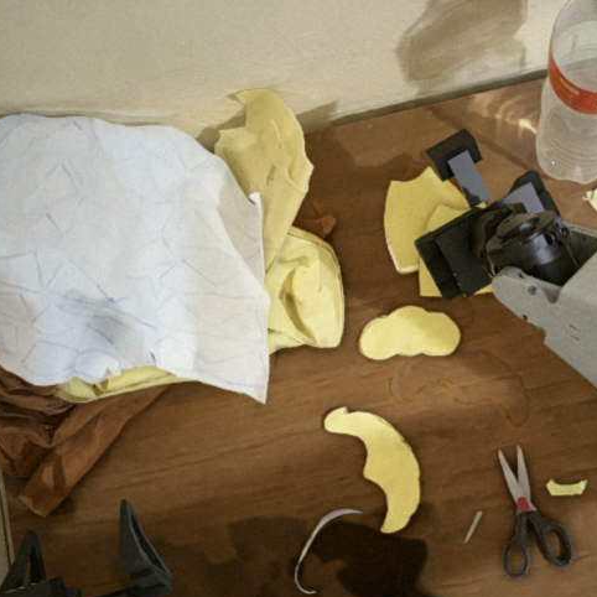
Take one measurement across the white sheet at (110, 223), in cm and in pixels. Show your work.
Real span ≈ 25.0 cm
Endpoints: (98, 382), (118, 123)
Apparent span = √((118 − 98)² + (382 − 123)²) = 260 px
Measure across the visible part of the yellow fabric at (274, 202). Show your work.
Real span ≈ 26.7 cm
Endpoints: (244, 90), (314, 346)
Apparent span = √((314 − 244)² + (346 − 90)²) = 265 px
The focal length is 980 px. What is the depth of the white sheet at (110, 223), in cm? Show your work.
Distance = focal length × real span ÷ apparent span = 980 × 25.0 ÷ 260 = 94.2 cm
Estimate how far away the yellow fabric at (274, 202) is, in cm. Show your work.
Distance = focal length × real span ÷ apparent span = 980 × 26.7 ÷ 265 = 98.7 cm
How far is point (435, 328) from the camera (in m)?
1.018
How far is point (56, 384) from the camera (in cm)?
93.4
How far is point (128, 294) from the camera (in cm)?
91.9
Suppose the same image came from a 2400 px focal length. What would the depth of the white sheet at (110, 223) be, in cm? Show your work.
Distance = focal length × real span ÷ apparent span = 2400 × 25.0 ÷ 260 = 230.8 cm
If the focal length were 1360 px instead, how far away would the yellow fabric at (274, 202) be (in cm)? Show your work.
Distance = focal length × real span ÷ apparent span = 1360 × 26.7 ÷ 265 = 137.0 cm
